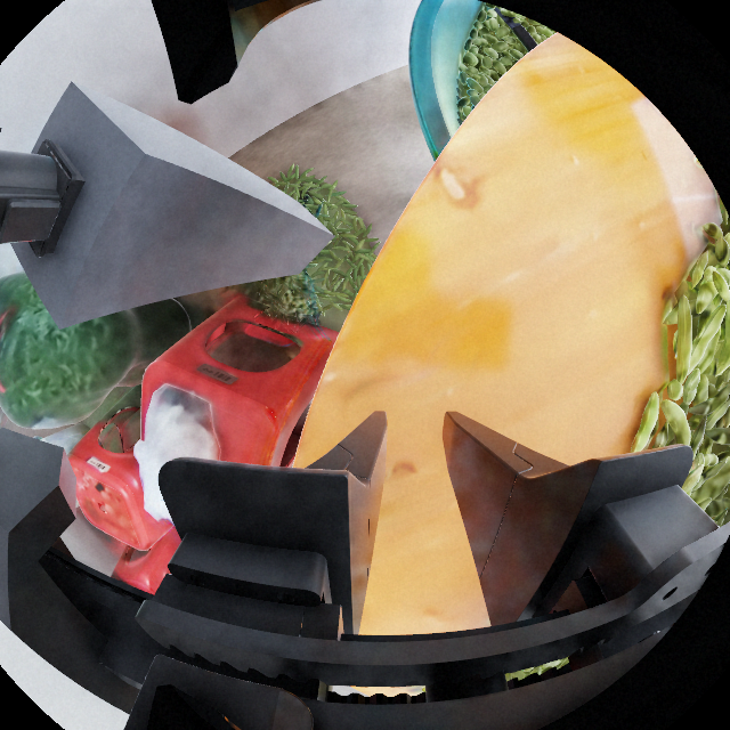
Seen from the camera, of the loose pod @ x=647, y=430 and pixel x=122, y=557 the further one is pixel x=122, y=557.
Seen from the camera, pixel x=17, y=365 lies further off than pixel x=315, y=703 by about 40cm.
Measured from the camera, pixel x=443, y=69 is 18cm away.
